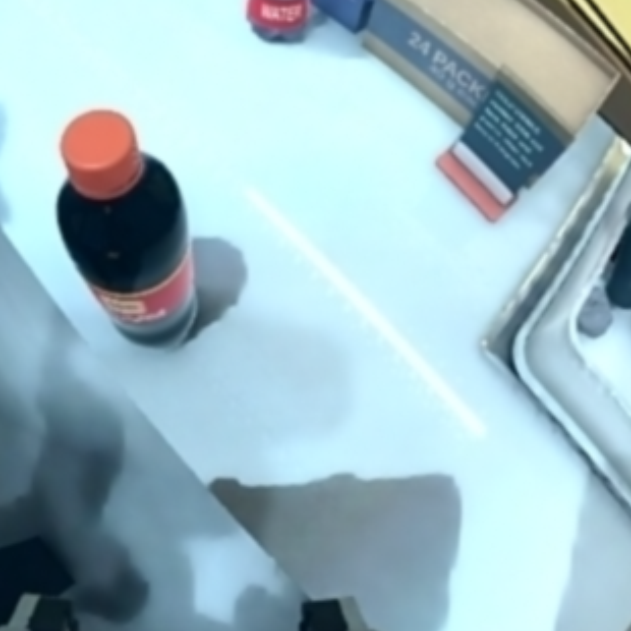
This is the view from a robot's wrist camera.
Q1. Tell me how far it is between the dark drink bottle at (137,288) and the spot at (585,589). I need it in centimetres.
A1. 44.0

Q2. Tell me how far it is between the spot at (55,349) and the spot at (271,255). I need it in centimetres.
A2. 95.0

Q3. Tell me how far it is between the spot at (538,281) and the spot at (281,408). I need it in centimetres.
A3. 25.7

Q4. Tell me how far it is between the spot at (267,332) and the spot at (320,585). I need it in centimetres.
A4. 19.4

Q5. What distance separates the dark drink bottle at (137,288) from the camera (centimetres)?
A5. 24.2

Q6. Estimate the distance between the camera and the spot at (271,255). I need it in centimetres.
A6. 42.0

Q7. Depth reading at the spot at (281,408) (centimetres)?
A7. 38.7

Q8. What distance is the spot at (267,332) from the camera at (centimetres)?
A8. 40.2

